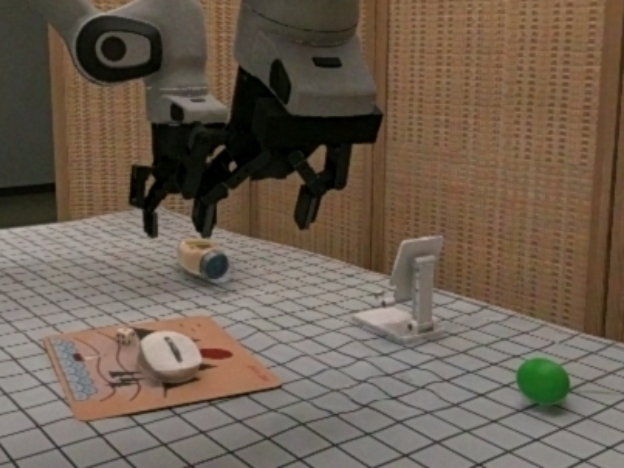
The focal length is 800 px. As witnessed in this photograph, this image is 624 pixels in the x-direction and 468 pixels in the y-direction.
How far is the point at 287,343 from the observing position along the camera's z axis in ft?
3.10

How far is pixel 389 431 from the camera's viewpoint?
2.362 ft

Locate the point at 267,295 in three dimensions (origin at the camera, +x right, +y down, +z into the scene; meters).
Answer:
(-0.064, 0.087, 1.146)

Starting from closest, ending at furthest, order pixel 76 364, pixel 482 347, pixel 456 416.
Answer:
pixel 456 416, pixel 76 364, pixel 482 347

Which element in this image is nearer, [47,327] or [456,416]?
[456,416]

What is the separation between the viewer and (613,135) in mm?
1237

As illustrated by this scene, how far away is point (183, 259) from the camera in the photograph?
1270 mm

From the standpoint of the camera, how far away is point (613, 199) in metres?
1.26

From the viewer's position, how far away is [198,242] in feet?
4.29

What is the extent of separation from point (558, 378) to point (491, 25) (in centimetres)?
79.4

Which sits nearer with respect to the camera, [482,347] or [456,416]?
[456,416]

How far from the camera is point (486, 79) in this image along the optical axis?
1394 mm

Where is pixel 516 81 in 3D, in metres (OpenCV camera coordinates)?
(0.347, -0.260, 1.353)

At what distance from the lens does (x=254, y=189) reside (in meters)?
2.04

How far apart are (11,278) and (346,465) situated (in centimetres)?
77.0

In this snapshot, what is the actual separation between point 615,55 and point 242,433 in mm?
854

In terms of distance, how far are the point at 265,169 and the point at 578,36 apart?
80.6 centimetres

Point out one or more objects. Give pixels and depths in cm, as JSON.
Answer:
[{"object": "white mouse", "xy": [172, 364], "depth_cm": 81.9}, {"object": "white phone stand", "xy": [406, 276], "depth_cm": 96.9}]
